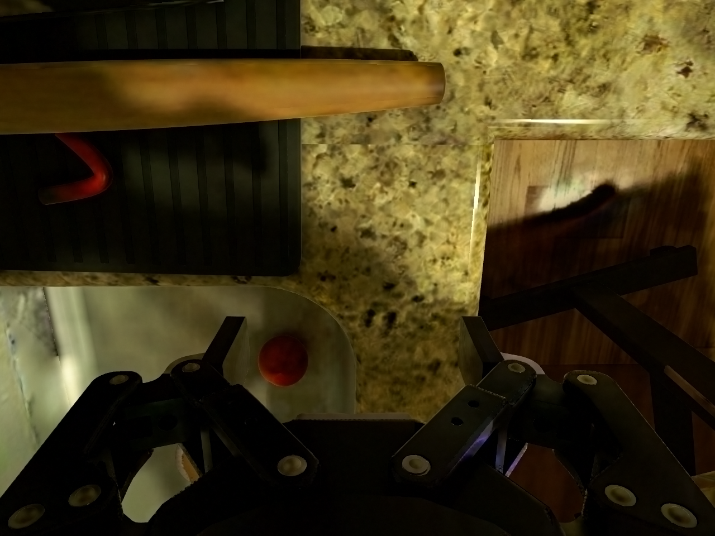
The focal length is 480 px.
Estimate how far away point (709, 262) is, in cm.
137.1
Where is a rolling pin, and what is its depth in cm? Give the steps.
Position in the image: (90, 108)
Endpoints: (221, 58), (223, 123)
Size in pixels = √((223 - 221)² + (123 - 58)²) = 65 px
True size ≈ 3.7 cm
Distance = focal length · true size / size in pixels = 480 · 3.7 / 65 = 27.3 cm
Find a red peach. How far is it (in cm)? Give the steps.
Position in the image: (274, 360)
Endpoints: (283, 335), (283, 386)
Size in pixels = 386 - 335 = 51 px
True size ≈ 6.5 cm
Distance = focal length · true size / size in pixels = 480 · 6.5 / 51 = 61.2 cm
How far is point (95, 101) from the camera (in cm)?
28.1
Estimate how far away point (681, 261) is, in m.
1.257
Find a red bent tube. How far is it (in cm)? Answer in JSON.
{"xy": [96, 187], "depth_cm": 32.8}
